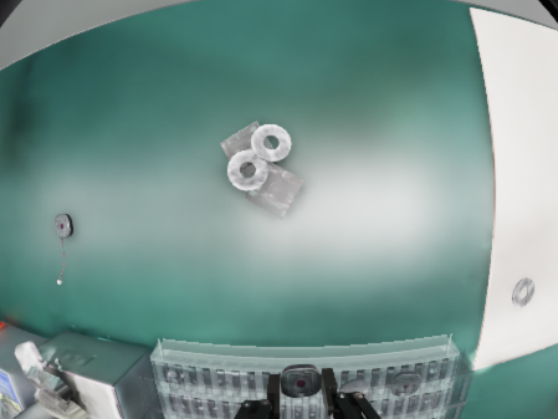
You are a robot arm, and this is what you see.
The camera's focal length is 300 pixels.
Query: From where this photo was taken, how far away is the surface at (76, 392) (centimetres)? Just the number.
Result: 20.2
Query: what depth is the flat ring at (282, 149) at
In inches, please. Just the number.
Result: 9.7
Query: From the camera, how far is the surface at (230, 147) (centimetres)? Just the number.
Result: 24.9
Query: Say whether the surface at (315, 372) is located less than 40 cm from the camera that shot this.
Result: Yes
